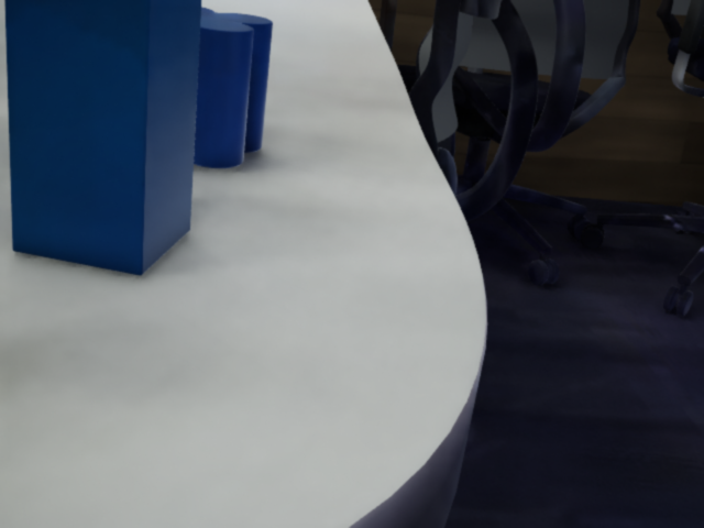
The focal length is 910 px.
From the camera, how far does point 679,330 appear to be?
2.031m

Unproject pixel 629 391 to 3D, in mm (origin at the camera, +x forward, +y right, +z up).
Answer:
(1745, 530, -243)

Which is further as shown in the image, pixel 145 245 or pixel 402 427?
pixel 145 245

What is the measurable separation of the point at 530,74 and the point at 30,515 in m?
1.374

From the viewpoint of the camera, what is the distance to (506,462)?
1.473 metres

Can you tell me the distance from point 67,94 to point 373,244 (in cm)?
8.1

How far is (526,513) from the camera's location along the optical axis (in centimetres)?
135.7

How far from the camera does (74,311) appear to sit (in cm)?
17.3

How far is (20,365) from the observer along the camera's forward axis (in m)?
0.154

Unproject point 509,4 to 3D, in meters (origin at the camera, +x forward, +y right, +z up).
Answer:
(1.385, 0.239, 0.393)

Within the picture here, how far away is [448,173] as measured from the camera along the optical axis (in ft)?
4.304

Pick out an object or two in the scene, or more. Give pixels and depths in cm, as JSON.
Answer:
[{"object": "blue block", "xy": [106, 152], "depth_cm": 18.1}, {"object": "chair", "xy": [432, 69], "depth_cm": 122.0}]

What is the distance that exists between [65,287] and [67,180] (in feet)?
0.071

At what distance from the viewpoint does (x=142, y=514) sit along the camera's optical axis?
12.3cm

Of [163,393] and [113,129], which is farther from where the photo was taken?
[113,129]

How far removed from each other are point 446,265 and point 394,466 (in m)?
0.085

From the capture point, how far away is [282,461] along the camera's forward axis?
13.8 centimetres
